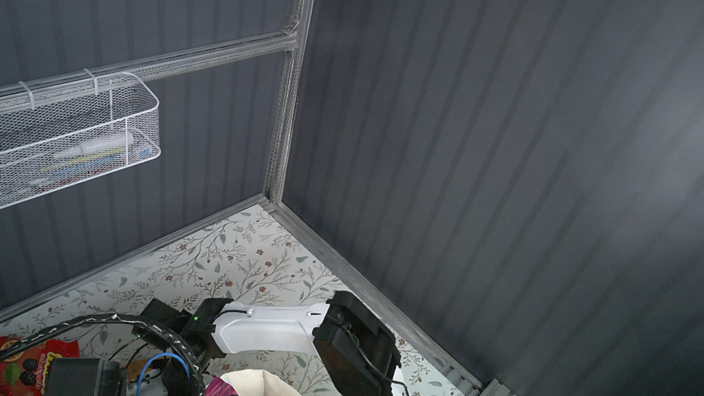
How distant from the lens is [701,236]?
74.6 cm

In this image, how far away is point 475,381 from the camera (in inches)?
46.67

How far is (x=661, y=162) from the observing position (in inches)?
29.36

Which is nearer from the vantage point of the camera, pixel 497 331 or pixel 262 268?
pixel 497 331

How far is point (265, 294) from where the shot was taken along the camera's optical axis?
1.186 metres

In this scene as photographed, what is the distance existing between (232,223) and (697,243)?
0.966 metres

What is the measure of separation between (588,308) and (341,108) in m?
0.628

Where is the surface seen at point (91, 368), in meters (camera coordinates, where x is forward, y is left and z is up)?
(0.427, 0.208, -0.136)

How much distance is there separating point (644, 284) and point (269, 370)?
0.687m

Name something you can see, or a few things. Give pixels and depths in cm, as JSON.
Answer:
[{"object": "white mesh basket", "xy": [71, 133], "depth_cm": 76.8}]

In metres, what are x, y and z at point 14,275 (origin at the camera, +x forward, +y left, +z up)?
(1.030, 0.649, -0.149)

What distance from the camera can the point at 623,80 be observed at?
73.9 cm

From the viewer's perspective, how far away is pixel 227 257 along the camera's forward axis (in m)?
1.240

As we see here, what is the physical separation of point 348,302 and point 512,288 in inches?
16.73

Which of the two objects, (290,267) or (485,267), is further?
(290,267)

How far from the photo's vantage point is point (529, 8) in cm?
79.3

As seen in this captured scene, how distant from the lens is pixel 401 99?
3.401 ft

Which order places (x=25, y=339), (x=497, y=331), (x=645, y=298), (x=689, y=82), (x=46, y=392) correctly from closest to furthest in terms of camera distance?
(x=25, y=339)
(x=46, y=392)
(x=689, y=82)
(x=645, y=298)
(x=497, y=331)
